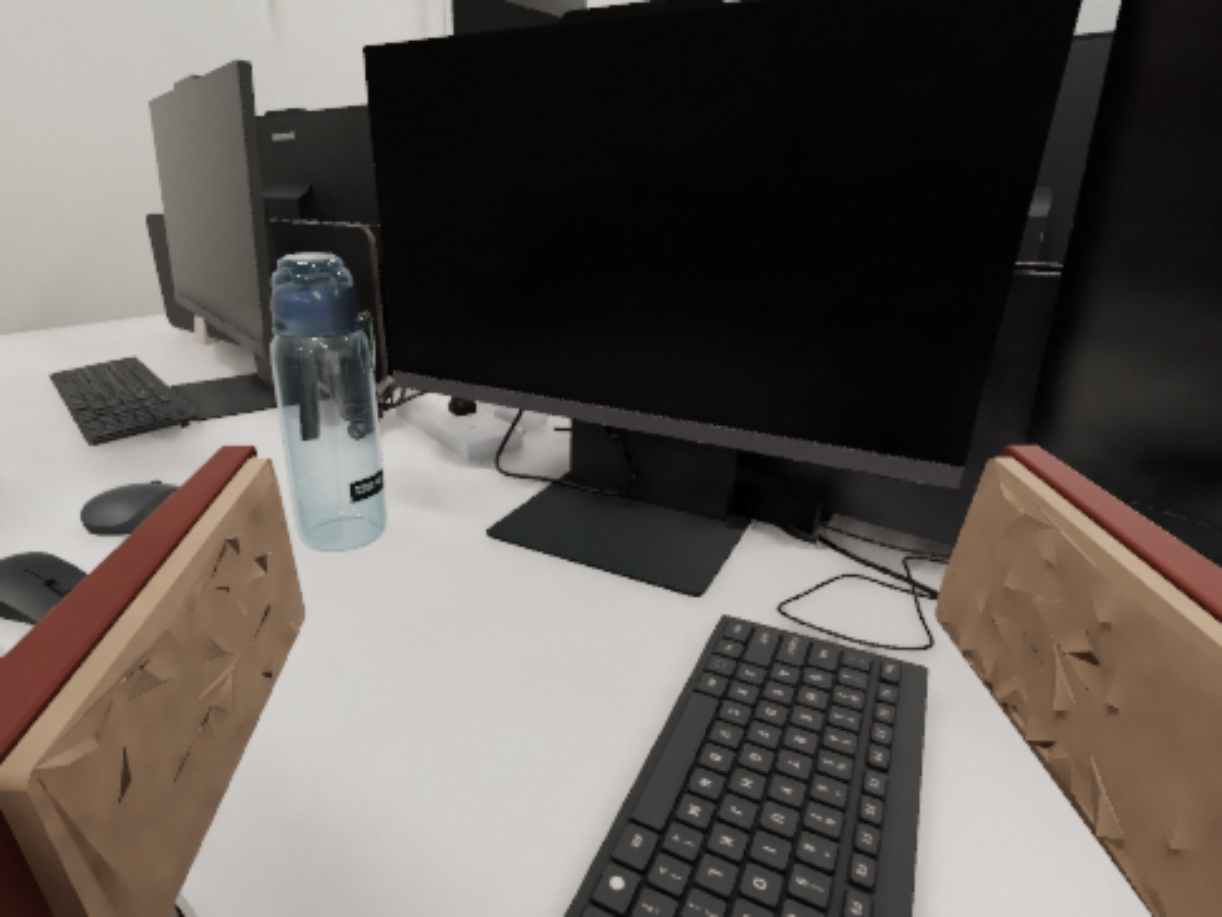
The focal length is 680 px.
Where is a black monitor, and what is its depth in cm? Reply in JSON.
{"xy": [706, 162], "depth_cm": 51.6}
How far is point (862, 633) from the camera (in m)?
0.523
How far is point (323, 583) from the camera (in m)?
0.587
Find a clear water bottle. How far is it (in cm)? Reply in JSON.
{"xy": [333, 512], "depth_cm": 61.3}
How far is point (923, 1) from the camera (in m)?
0.422
